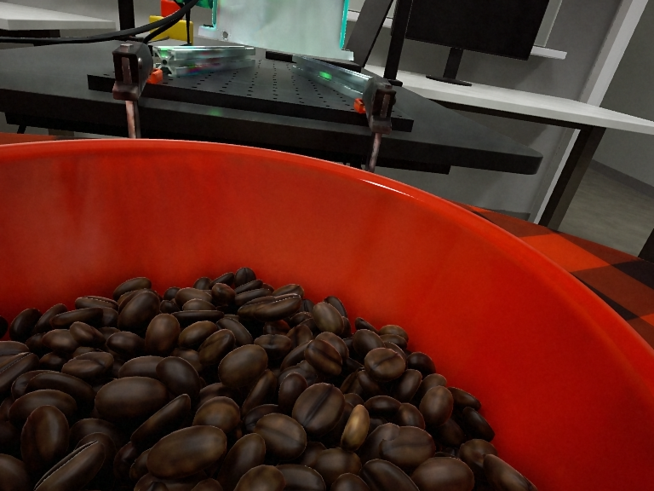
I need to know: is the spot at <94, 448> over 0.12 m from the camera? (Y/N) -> N.
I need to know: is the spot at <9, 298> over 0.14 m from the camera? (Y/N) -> N.
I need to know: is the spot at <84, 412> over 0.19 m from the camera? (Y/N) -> N.
